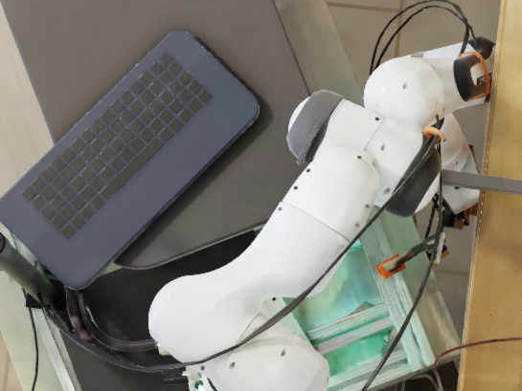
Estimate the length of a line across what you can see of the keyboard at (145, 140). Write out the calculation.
Physical span ≈ 37.0 cm
Edge pixels: (32, 254), (222, 65)
Span in the image = sqrt((222 - 32)^2 + (254 - 65)^2) = 268 px
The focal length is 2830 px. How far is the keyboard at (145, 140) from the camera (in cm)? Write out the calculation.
Distance from the camera = focal length * physical span / span in the image = 2830 * 37.0 / 268 = 390.7 cm
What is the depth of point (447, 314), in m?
4.137
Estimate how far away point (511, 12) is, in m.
4.086
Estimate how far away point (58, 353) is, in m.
4.053
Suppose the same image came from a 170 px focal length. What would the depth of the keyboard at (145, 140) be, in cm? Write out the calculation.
Distance from the camera = focal length * physical span / span in the image = 170 * 37.0 / 268 = 23.5 cm
